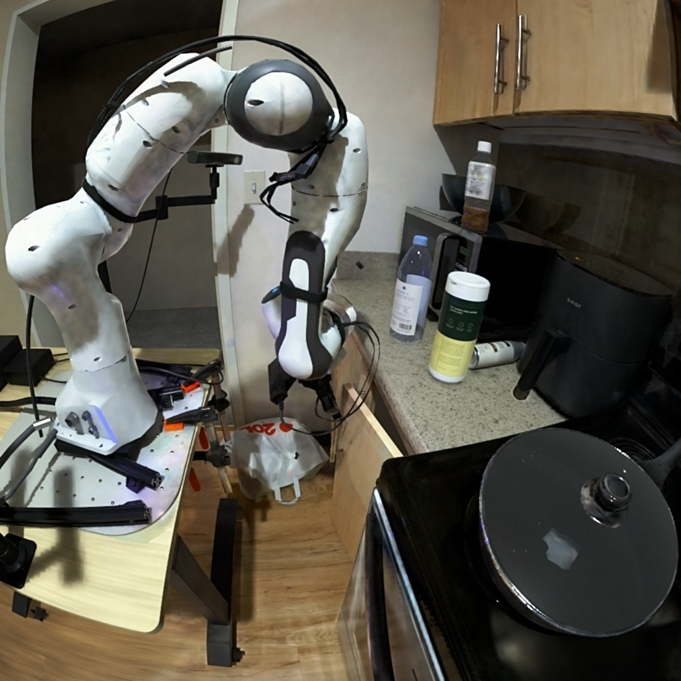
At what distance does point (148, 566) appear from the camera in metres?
0.33

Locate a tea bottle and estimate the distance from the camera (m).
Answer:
(478, 170), 0.628 m

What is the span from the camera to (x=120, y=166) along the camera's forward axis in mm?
286

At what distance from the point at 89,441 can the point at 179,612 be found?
0.84 m

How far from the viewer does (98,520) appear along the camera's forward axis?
344 millimetres

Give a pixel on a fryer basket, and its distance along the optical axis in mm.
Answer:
[552,355], 581 mm

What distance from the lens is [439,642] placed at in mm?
212

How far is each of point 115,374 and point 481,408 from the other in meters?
0.64

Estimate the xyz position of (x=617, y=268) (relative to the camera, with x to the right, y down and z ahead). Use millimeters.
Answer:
(592, -154, 530)

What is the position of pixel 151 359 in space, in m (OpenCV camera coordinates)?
(-0.481, 0.048, 0.758)

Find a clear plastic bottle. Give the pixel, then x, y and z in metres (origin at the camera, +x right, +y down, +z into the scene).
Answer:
(416, 280), at (0.165, -0.131, 0.705)

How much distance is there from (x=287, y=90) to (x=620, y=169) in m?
0.85

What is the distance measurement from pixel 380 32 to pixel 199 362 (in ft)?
3.82

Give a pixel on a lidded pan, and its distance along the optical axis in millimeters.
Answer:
(556,549), 200 millimeters

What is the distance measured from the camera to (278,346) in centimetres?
53.4

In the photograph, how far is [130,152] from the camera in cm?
28.0

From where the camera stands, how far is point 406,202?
1091 millimetres

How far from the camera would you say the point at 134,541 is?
1.172 feet

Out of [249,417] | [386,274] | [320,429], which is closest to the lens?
[386,274]

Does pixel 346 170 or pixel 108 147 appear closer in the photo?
pixel 108 147

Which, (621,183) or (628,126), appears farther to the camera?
(621,183)
